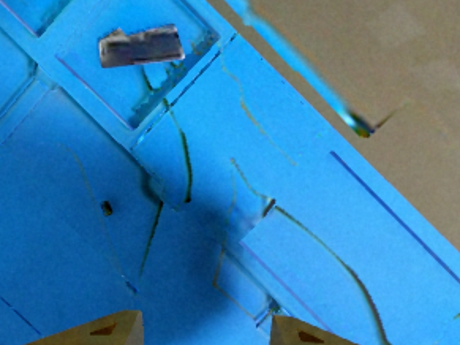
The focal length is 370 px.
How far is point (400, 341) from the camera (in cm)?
12.5
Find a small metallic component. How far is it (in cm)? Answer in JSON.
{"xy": [168, 43], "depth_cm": 11.4}
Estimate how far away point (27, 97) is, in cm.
11.9
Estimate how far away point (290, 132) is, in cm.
11.1
